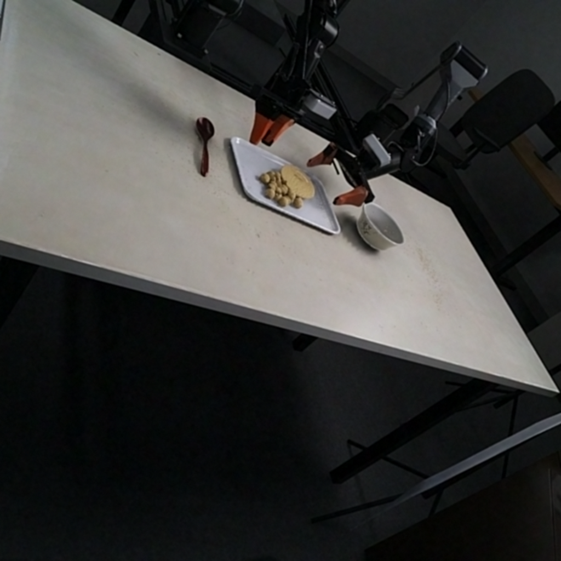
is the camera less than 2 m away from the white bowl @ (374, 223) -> Yep
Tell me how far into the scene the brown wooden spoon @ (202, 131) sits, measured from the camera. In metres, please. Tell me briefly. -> 1.12 m, roughly.
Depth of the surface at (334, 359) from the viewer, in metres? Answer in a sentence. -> I'd say 2.29 m.
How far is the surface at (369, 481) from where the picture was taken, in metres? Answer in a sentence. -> It's about 1.96 m away.
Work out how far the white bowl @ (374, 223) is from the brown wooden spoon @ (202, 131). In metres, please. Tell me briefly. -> About 0.46 m apart.
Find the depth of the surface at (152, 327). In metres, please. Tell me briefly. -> Roughly 1.77 m from the viewpoint.
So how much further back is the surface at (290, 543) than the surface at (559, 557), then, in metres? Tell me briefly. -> 0.24 m behind.
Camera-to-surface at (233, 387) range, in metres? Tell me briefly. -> Somewhere near 1.83 m.
